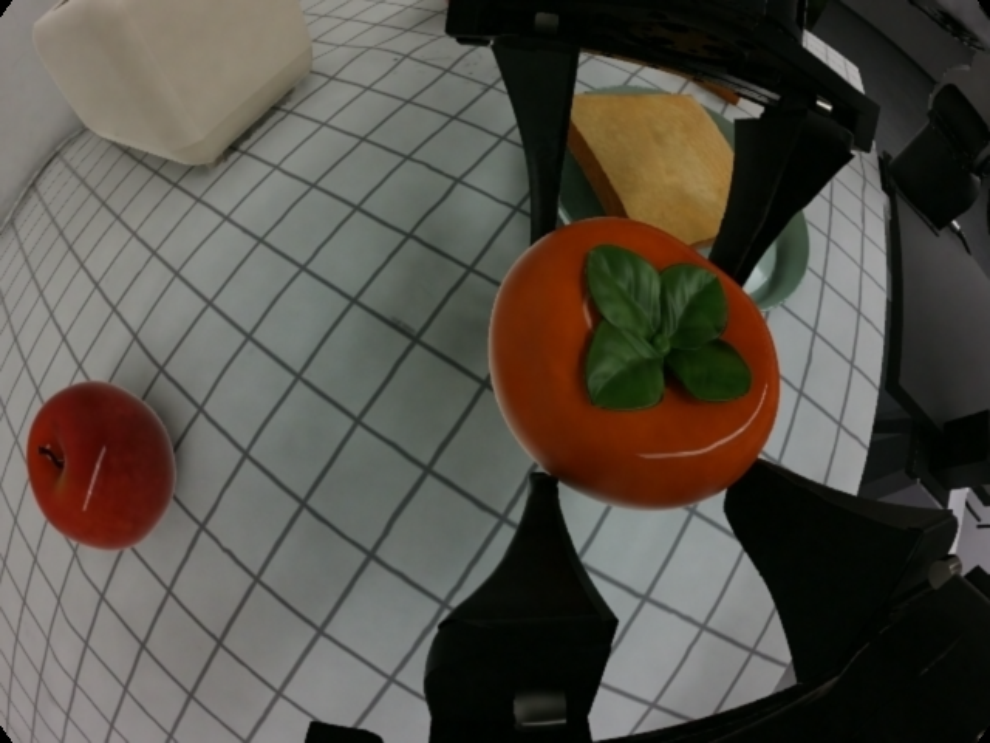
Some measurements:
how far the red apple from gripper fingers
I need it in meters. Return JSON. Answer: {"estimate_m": 0.19}
